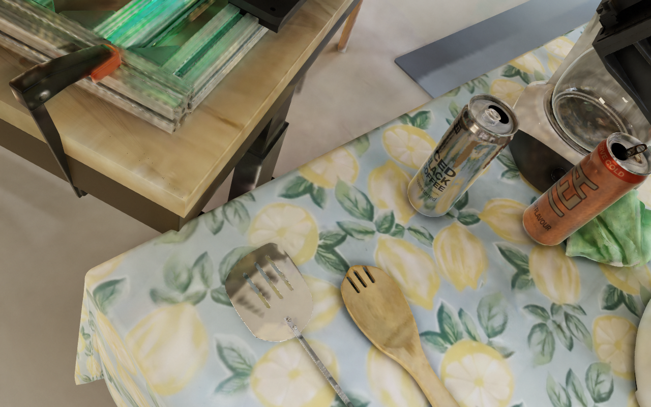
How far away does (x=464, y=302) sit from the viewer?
1.775 ft

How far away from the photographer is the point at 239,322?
0.46m

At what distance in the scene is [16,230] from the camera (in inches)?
47.70

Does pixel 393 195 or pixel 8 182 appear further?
pixel 8 182

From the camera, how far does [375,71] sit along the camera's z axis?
1912mm

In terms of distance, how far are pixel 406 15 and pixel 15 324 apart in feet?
6.05

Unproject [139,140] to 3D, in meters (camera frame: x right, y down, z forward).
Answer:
(-0.172, -0.059, 0.464)

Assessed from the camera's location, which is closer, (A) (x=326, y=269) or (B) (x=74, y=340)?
(A) (x=326, y=269)

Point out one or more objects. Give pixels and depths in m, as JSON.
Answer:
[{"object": "slotted wooden spoon", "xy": [382, 323], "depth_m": 0.495}, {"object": "slotted turner", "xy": [286, 315], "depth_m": 0.475}, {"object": "orange can", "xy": [599, 177], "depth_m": 0.516}, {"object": "tall silver can", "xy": [428, 193], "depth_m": 0.557}]

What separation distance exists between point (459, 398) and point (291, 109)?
4.355ft

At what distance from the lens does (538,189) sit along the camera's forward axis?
670mm

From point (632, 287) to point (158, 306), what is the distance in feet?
1.83

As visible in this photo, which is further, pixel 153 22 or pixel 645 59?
pixel 153 22

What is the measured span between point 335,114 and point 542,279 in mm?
1226

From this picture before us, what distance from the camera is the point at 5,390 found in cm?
102.7

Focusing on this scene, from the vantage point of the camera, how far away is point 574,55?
2.233 feet

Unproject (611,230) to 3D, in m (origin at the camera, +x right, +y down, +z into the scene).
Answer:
(0.353, 0.034, 0.619)

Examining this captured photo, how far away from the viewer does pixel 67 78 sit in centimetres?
40.7
